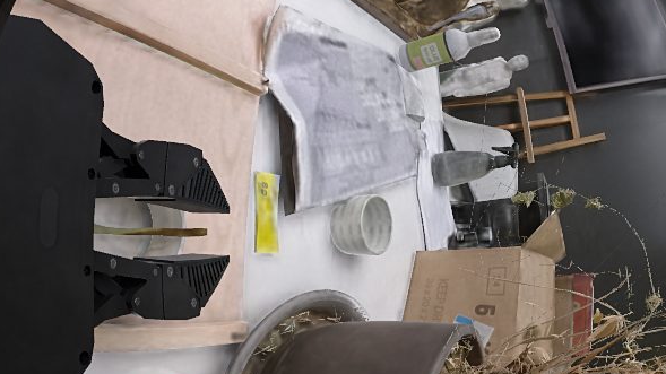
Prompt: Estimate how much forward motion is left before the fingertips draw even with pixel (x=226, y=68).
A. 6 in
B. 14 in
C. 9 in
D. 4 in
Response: D

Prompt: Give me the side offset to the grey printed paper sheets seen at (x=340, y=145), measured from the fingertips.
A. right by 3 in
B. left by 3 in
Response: A

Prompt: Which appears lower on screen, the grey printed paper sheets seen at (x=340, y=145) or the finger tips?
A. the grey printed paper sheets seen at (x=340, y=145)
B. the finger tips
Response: B

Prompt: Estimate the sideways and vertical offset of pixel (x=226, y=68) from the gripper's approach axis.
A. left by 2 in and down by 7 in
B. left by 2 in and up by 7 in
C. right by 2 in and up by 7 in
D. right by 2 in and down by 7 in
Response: B

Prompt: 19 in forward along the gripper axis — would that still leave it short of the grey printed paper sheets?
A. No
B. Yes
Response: A

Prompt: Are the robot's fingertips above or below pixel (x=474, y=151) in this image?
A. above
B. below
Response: B

